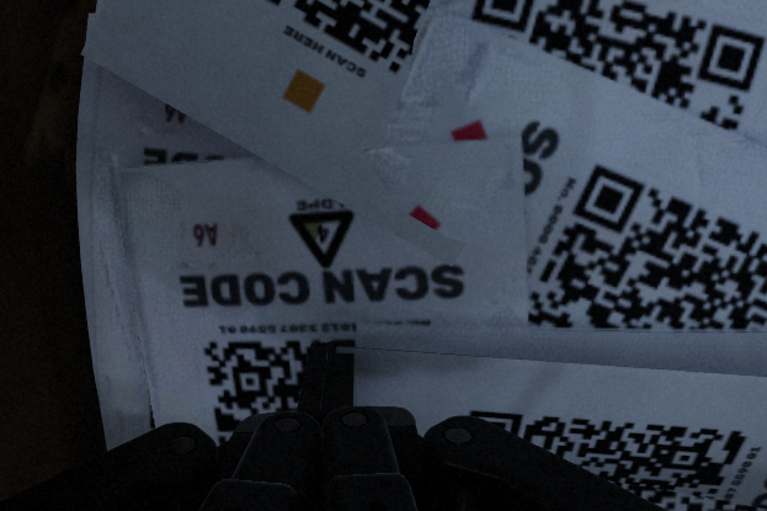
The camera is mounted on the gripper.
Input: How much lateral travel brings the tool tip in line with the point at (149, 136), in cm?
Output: 5.2 cm to the left
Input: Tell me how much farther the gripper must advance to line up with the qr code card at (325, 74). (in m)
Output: 0.005 m
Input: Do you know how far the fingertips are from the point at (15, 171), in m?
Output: 0.096 m
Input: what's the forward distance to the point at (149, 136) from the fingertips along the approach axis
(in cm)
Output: 2.5 cm
